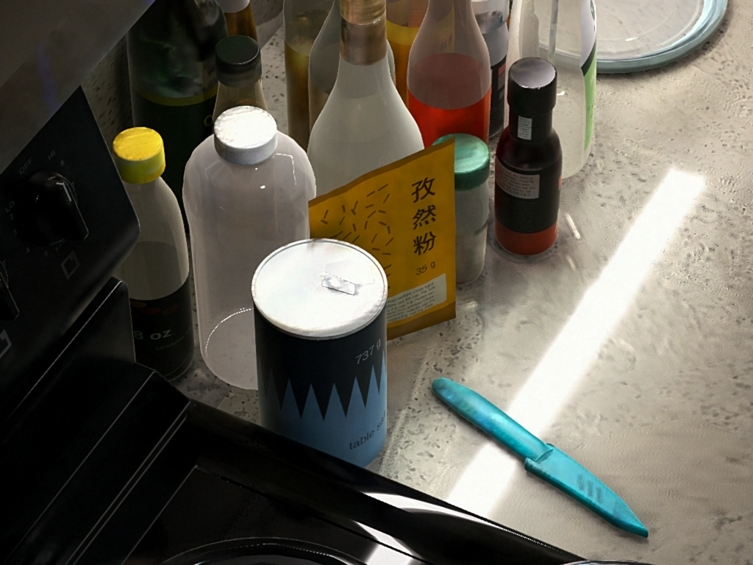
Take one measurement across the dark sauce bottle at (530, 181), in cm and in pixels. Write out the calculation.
True span ≈ 4.6 cm
Endpoints: (494, 180), (561, 182)
Apparent span = √((561 - 494)² + (182 - 180)²) = 67 px
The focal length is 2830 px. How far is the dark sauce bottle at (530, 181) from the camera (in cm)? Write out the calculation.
Depth = focal length · true span / apparent span = 2830 · 4.6 / 67 = 194.3 cm
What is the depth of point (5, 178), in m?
1.63
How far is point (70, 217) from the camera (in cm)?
165.1
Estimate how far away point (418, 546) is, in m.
1.77
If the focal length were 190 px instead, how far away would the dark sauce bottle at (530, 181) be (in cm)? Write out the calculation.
Depth = focal length · true span / apparent span = 190 · 4.6 / 67 = 13.0 cm
